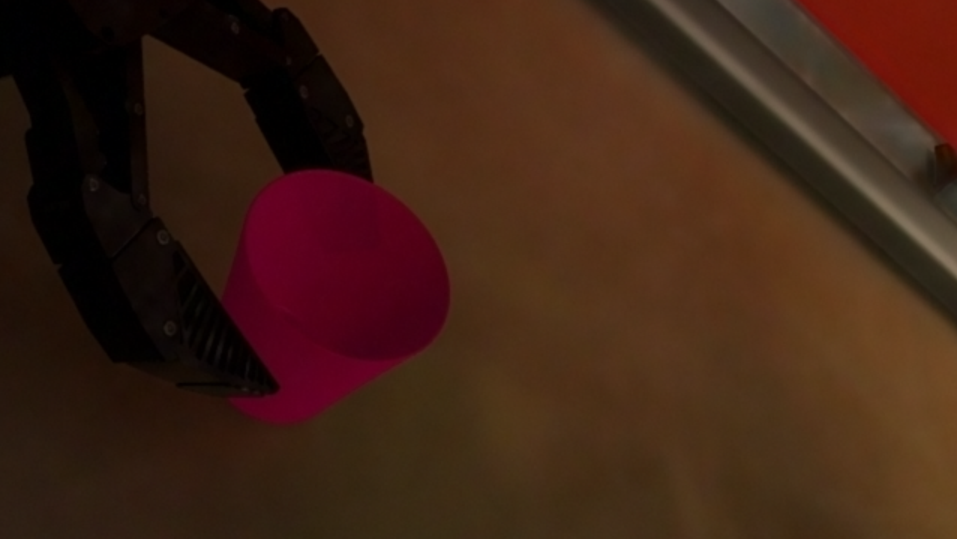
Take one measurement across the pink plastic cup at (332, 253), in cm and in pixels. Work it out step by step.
True size: about 8.6 cm
Endpoints: (327, 169), (341, 397)
Size in pixels = sqrt((341 - 327)^2 + (397 - 169)^2) = 228 px
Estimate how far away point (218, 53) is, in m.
0.304
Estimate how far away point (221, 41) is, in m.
0.295
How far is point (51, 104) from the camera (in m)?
0.244
